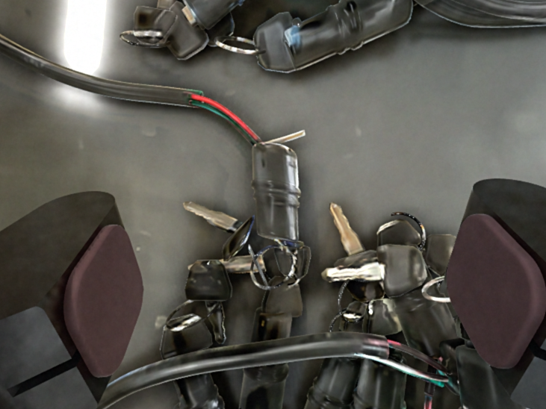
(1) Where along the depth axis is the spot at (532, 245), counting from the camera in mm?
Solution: 64 millimetres
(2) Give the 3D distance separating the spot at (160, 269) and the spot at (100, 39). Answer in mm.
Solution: 132 millimetres
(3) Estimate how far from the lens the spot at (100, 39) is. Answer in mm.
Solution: 175 millimetres
